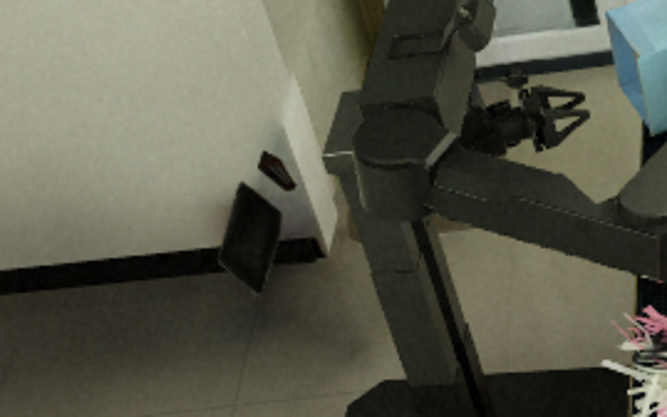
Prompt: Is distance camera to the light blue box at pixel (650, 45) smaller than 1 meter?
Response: No.

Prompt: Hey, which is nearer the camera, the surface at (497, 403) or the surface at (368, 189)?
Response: The surface at (368, 189).

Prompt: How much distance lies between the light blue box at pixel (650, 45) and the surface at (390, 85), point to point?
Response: 0.56 meters.

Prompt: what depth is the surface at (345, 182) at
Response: 2.57 meters.

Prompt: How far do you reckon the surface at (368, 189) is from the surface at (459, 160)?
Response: 0.13 meters.

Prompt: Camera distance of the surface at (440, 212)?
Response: 2.30 meters.

